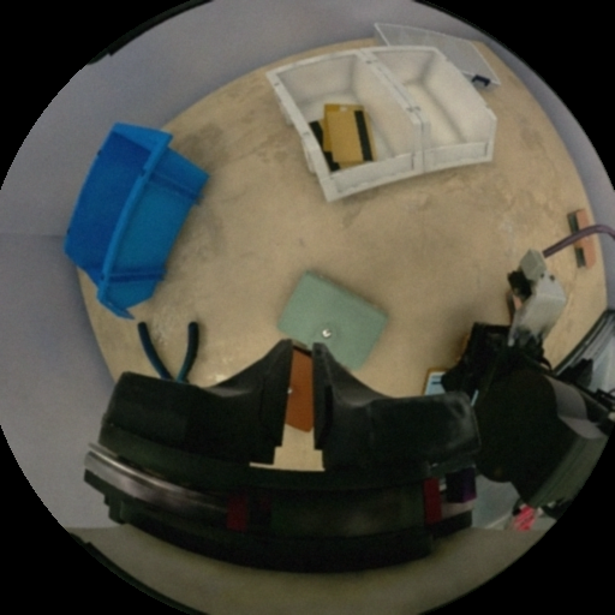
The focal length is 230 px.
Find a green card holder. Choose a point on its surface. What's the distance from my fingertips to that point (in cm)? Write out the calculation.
Where the fingertips would meet: pixel (302, 339), depth: about 14.3 cm
Green card holder: pixel (358, 335), depth: about 23.8 cm
Forward = object depth - fingertip depth = 23.8 - 14.3 = 9.5 cm
Right of the fingertips: about 5.8 cm
Down from the fingertips: about 1.0 cm
Distance = sqrt(forward^2 + right^2 + down^2) = sqrt(9.5^2 + 5.8^2 + 1.0^2) = 11.2 cm
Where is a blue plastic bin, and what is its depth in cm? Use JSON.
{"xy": [125, 262], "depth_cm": 20.7}
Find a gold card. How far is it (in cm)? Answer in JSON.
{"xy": [347, 123], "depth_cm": 22.0}
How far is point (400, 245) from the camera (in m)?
0.246
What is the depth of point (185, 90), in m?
0.215
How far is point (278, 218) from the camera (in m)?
0.259
